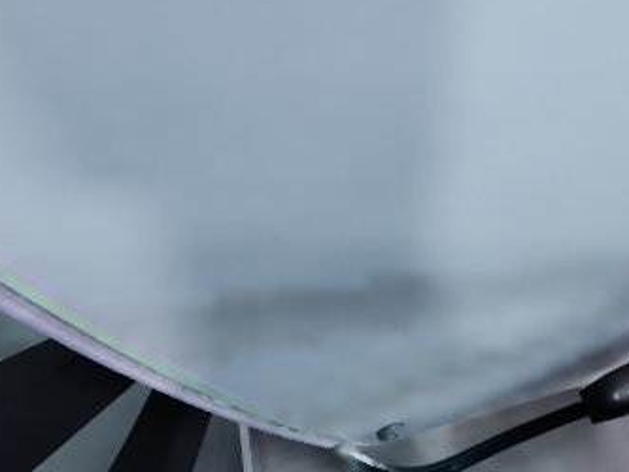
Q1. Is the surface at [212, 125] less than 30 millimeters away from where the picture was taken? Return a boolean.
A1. False

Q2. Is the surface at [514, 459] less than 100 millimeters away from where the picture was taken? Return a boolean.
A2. False

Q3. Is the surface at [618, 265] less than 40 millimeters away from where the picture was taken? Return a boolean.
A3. False

